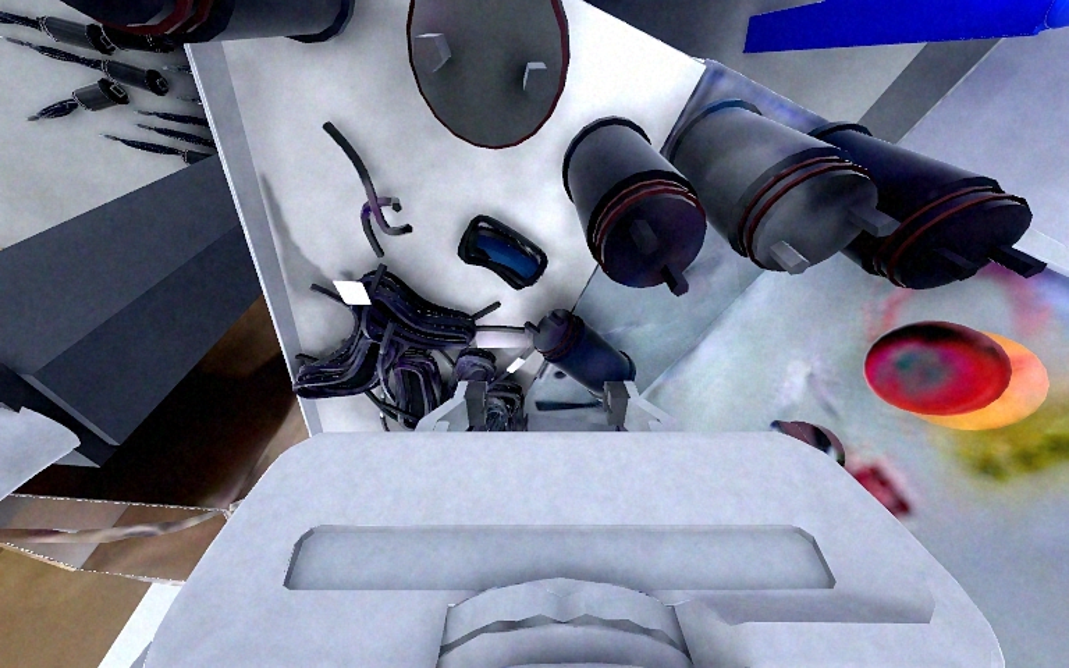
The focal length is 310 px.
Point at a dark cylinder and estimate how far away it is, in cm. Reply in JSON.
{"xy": [589, 356], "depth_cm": 22.4}
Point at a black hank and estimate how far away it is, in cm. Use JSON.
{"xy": [394, 305], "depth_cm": 20.2}
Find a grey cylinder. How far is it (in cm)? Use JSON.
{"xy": [801, 210], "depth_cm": 9.8}
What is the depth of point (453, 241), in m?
0.198
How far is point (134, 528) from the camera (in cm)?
42.1
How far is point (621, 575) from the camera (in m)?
0.082
